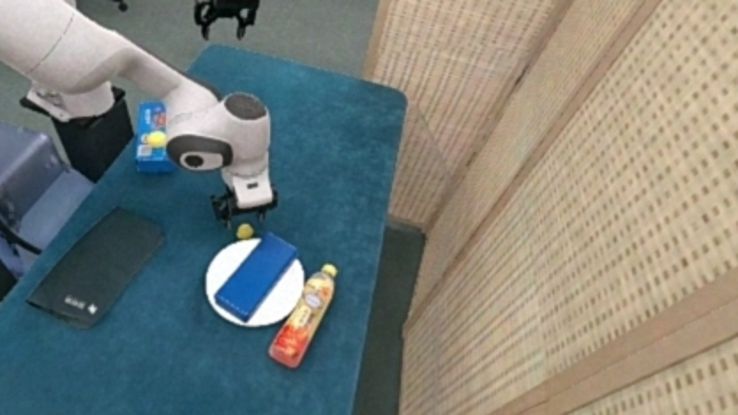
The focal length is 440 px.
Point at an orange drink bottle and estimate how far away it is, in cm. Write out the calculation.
Pixel: (297, 325)
Opposite edges: (281, 361), (326, 271)
Size in the image = sqrt((326 - 281)**2 + (361 - 271)**2) = 101 px
Physical size ~ 19.7 cm
Depth = focal length * physical size / size in the image = 440 * 19.7 / 101 = 85.8 cm
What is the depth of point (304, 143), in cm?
125.3
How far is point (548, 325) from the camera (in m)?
0.753
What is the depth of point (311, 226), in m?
1.067
